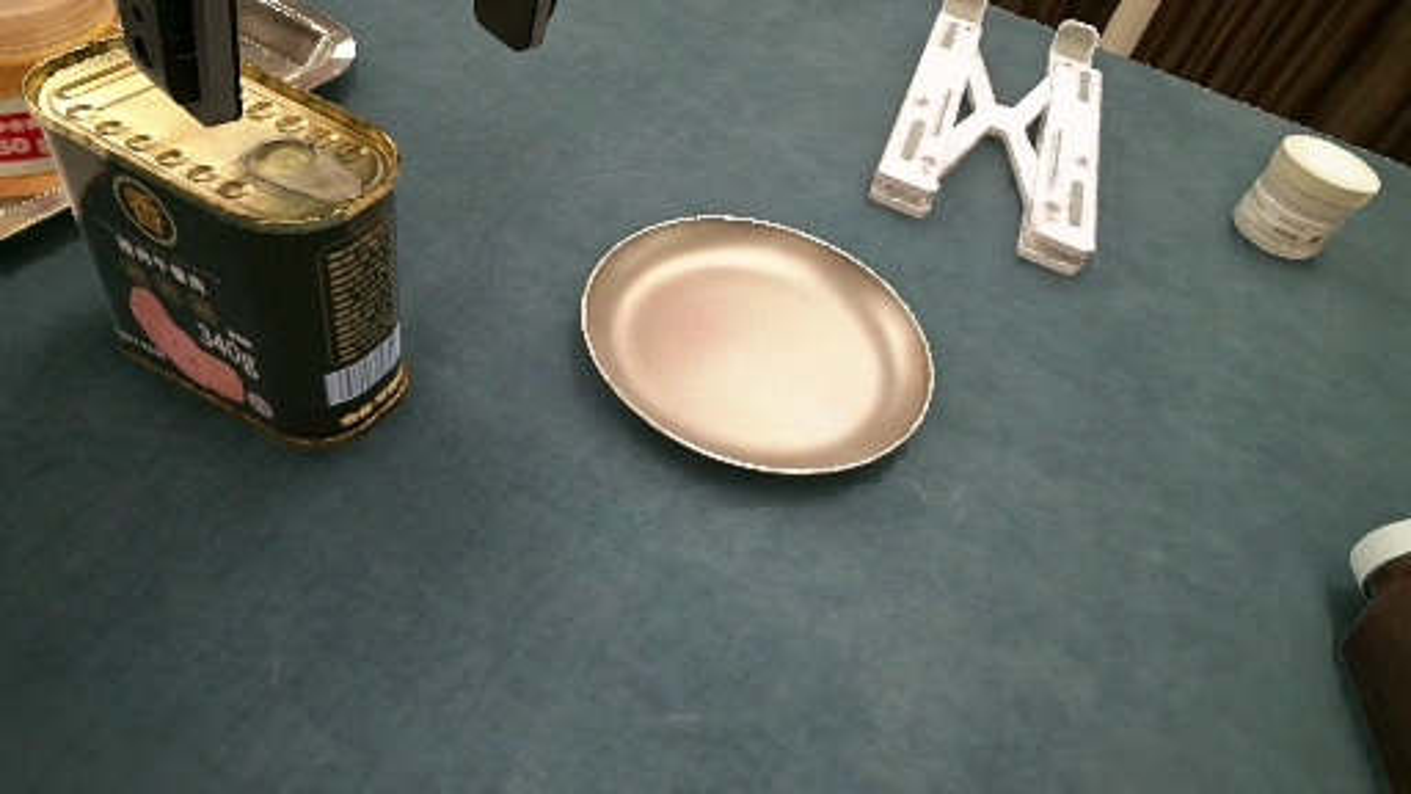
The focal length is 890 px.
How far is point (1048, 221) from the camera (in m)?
0.44
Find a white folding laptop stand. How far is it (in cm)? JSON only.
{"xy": [1048, 177], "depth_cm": 46.9}
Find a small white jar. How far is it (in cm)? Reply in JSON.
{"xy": [1307, 224], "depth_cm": 47.8}
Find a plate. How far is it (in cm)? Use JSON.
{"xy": [748, 310], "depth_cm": 36.9}
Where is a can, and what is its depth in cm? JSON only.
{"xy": [227, 277], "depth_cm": 23.5}
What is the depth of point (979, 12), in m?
0.62
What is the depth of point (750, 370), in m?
0.34
